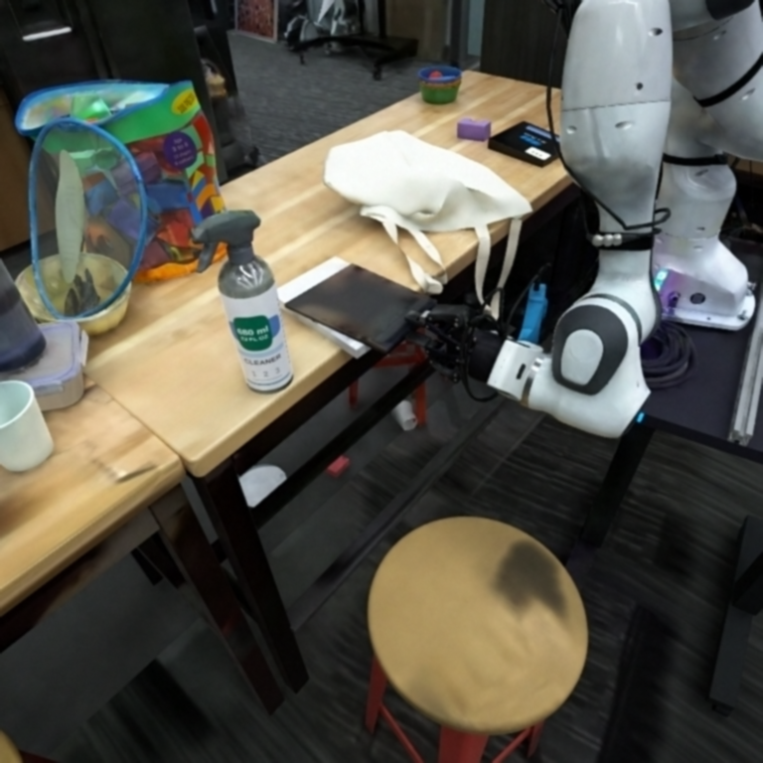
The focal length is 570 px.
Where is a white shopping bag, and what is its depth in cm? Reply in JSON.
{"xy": [420, 202], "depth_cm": 107.5}
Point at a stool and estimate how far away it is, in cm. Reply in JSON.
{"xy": [458, 634], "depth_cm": 87.4}
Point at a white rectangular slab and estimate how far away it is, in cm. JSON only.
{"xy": [342, 342], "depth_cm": 86.8}
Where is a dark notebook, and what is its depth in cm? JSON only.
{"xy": [355, 292], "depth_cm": 93.9}
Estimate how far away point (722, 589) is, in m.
1.62
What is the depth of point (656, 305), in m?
0.74
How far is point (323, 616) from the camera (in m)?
1.59
